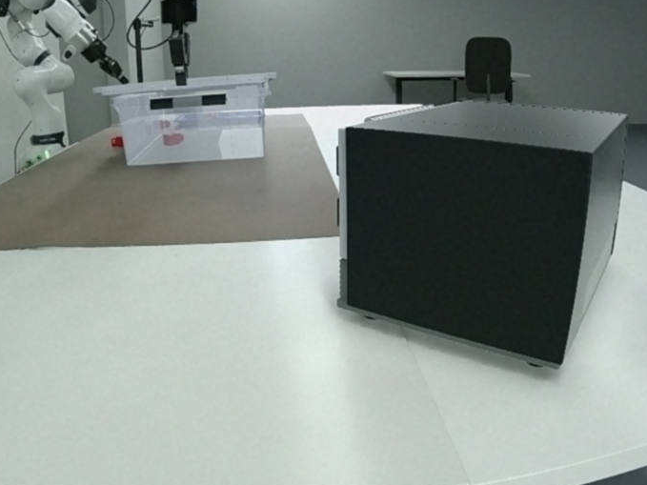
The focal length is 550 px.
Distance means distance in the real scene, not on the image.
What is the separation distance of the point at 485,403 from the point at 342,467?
0.13 meters

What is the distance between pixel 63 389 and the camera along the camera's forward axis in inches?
16.45

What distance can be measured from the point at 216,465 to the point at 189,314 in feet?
0.76

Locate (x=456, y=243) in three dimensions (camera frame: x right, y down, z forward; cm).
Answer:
(10.8, 0.1, 43.5)

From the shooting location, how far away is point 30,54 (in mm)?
1660

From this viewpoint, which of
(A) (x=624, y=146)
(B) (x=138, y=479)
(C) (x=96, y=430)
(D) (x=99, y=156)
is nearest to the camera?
(B) (x=138, y=479)

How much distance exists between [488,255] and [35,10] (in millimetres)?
1940

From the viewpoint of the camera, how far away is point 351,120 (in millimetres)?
1991

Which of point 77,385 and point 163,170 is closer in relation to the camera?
point 77,385

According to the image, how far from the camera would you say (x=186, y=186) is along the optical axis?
1.07 metres

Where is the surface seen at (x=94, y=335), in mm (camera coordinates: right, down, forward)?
(-225, 96, 507)

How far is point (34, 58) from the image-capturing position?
5.521 ft

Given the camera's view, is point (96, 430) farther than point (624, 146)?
No

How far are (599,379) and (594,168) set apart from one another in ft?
0.59

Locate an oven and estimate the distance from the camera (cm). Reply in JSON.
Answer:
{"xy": [460, 252], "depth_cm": 43.6}

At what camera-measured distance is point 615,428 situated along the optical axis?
13.97 inches

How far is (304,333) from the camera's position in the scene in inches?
20.33

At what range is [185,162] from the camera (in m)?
1.30
